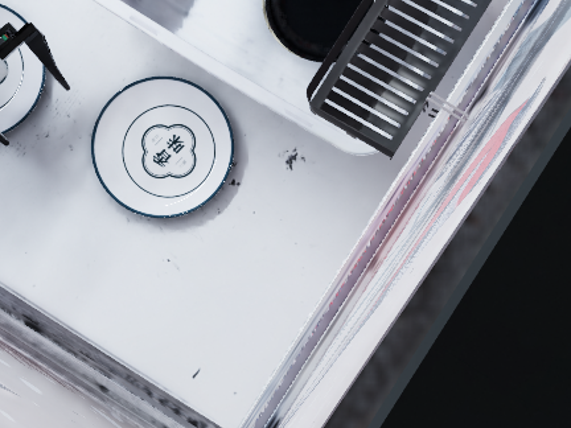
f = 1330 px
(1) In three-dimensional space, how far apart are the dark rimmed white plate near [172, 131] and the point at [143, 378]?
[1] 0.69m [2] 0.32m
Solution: 2
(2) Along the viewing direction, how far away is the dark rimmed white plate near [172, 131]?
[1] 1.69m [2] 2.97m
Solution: 1
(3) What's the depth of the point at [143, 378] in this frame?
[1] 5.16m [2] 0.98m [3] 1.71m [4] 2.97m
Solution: 3
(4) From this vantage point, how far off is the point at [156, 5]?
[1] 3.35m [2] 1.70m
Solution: 2
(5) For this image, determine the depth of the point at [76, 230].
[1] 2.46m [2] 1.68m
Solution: 2
